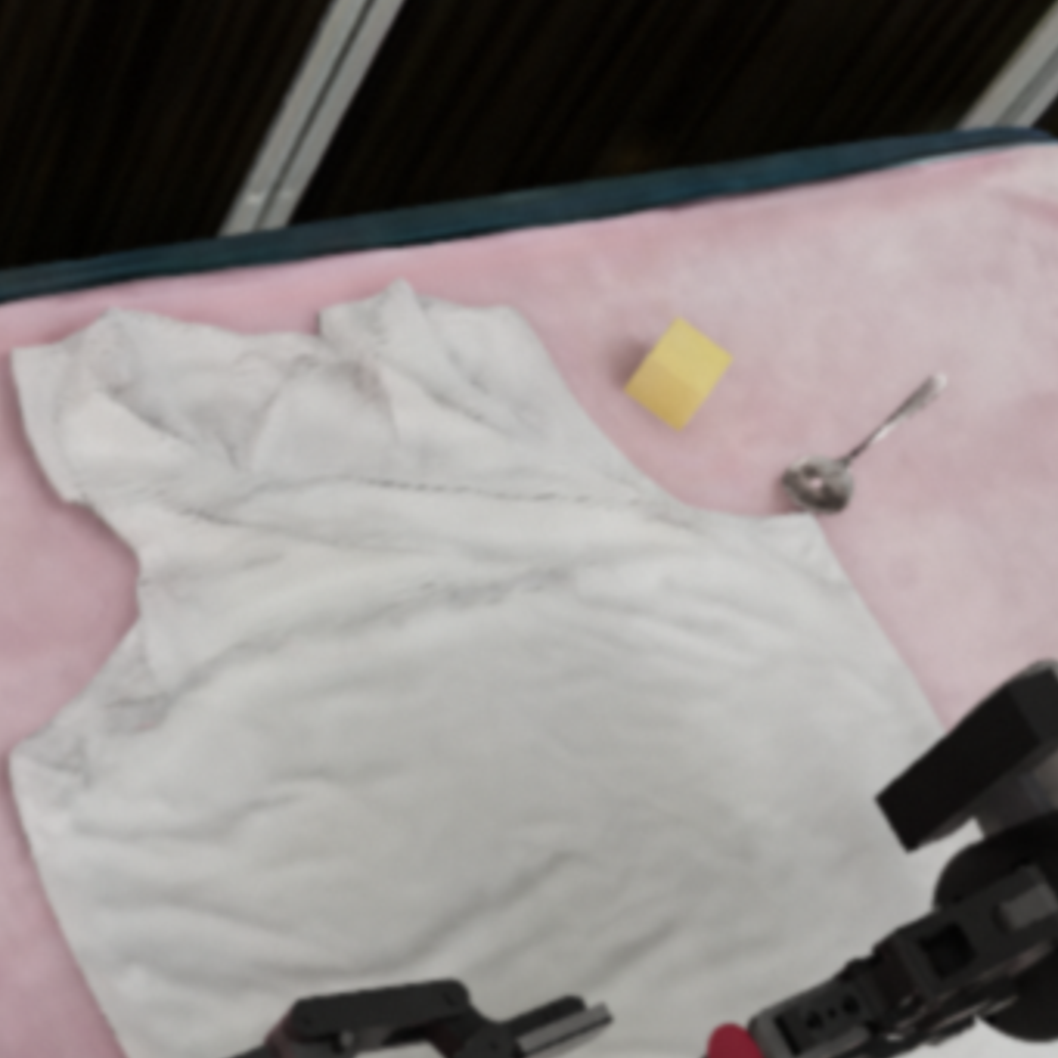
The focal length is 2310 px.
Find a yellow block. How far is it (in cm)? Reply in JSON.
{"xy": [687, 373], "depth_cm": 115.0}
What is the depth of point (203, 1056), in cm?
89.1
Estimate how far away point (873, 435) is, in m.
1.228
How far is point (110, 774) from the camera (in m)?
0.938
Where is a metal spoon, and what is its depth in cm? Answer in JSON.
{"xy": [798, 488], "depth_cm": 118.6}
